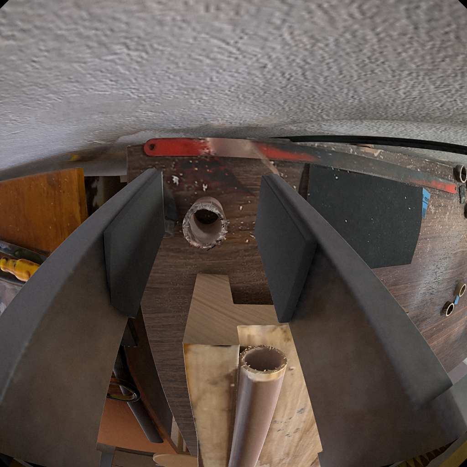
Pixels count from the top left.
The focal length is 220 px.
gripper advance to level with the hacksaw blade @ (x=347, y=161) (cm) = 6
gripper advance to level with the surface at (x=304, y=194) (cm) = 5
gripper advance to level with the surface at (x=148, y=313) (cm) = 2
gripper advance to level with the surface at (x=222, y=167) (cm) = 5
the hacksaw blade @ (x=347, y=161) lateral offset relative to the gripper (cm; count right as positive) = 10
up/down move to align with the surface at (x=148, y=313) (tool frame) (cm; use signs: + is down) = 10
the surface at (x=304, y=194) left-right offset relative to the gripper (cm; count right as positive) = 6
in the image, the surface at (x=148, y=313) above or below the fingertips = below
